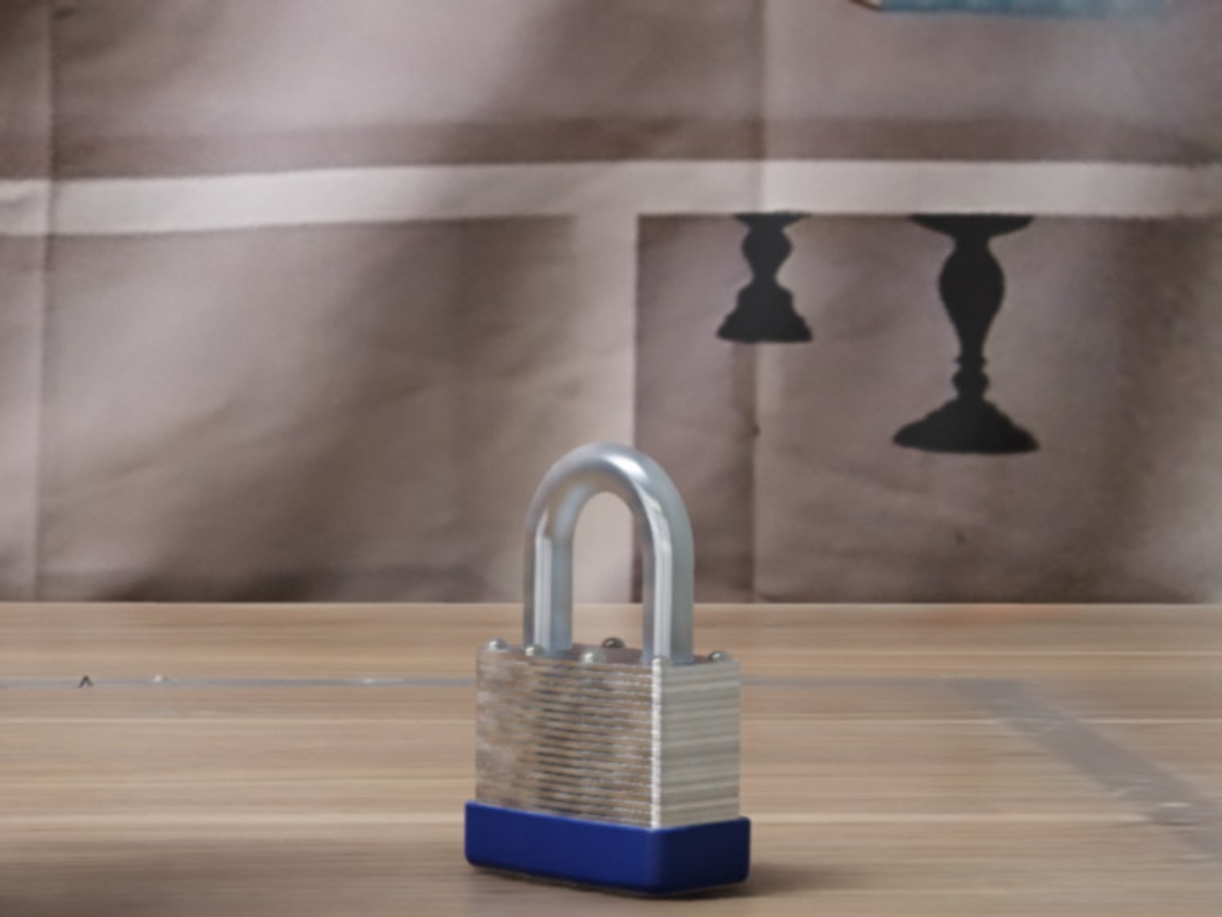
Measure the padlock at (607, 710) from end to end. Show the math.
True size ≈ 7.7 cm
Endpoints: (607, 442), (607, 889)
Apparent size = 889 - 442 = 447 px
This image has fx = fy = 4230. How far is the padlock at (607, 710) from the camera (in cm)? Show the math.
Depth = focal length · true size / apparent size = 4230 · 7.7 / 447 = 72.9 cm
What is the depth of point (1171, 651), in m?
1.18
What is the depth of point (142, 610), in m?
1.29
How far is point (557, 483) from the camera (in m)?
0.74
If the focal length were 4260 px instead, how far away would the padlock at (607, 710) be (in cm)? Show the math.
Depth = focal length · true size / apparent size = 4260 · 7.7 / 447 = 73.4 cm
